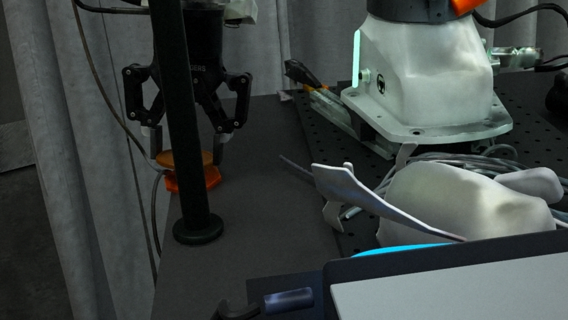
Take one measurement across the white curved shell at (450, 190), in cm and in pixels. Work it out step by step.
Real size ≈ 16.7 cm
Endpoints: (326, 199), (560, 183)
Size in pixels = √((560 - 326)² + (199 - 183)²) = 235 px
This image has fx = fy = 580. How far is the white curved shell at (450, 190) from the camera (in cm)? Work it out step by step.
Depth = focal length × real size / size in pixels = 580 × 16.7 / 235 = 41.2 cm
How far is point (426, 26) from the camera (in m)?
0.63
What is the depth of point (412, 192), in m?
0.44
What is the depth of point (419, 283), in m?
0.28
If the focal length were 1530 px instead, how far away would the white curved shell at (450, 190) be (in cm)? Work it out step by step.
Depth = focal length × real size / size in pixels = 1530 × 16.7 / 235 = 108.7 cm
